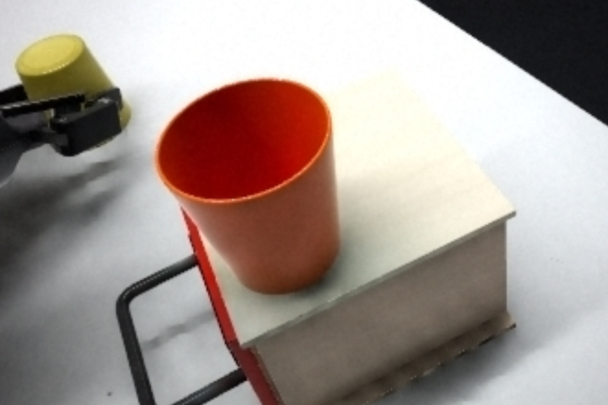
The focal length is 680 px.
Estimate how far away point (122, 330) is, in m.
0.407
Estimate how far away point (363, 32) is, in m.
0.689
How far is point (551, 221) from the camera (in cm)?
49.0
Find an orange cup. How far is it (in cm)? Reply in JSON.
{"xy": [286, 192], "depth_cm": 27.4}
